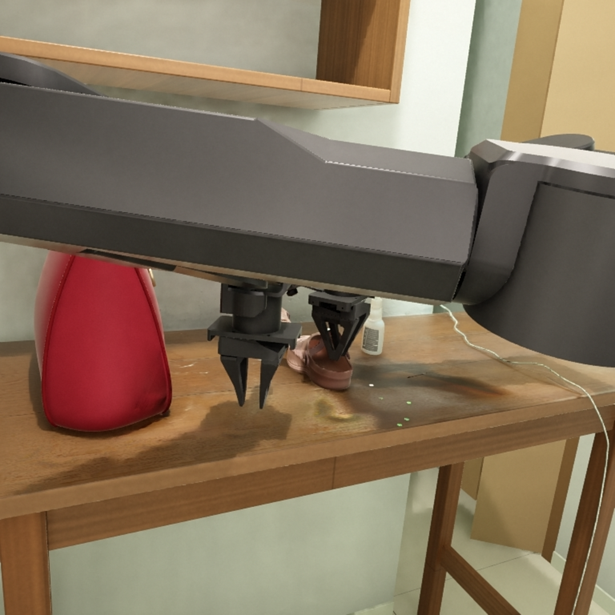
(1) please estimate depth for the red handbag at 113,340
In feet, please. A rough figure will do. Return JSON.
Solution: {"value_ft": 2}
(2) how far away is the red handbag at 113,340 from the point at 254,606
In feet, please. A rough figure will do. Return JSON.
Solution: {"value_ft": 3}
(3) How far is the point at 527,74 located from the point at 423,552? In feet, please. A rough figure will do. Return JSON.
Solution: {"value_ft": 5}
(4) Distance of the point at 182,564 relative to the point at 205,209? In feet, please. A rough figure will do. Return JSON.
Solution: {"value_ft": 4}
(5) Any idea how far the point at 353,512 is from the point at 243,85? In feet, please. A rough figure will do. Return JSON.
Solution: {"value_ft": 3}
